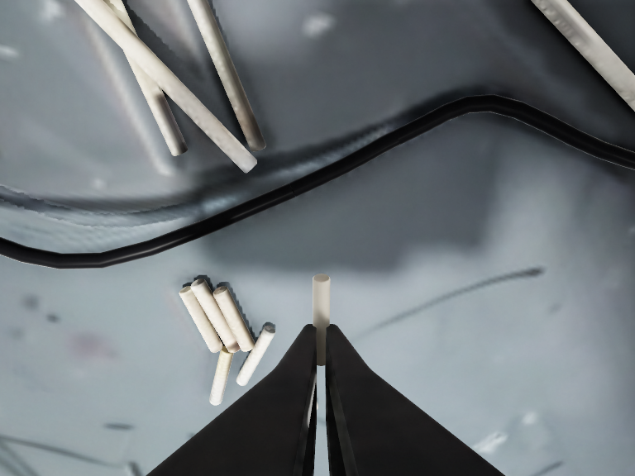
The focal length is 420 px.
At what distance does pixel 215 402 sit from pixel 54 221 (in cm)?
9.4

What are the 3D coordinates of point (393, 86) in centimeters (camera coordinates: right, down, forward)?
(2.3, -4.6, 13.0)

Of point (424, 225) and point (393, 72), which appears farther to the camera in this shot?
point (424, 225)

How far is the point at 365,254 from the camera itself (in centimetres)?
15.4

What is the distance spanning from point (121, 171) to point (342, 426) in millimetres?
114

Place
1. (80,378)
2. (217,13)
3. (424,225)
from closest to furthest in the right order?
(217,13) < (424,225) < (80,378)

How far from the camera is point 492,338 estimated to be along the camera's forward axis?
0.169 metres

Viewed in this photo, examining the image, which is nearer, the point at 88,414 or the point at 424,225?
the point at 424,225

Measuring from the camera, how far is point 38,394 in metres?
0.185

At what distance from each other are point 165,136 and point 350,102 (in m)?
0.059

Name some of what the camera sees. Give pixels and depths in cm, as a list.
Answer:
- long stick (560, 13): 11.6 cm
- black glue gun cord (370, 154): 13.2 cm
- cream stick (140, 49): 11.6 cm

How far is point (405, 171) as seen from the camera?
141mm

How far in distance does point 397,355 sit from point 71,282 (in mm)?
130

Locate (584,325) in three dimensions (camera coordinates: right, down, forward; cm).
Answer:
(10.4, 3.4, 16.6)

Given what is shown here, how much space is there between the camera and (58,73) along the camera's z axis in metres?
0.129

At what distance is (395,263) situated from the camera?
15.5 cm

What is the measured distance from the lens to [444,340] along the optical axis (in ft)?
0.557

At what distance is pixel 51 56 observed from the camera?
5.02 inches
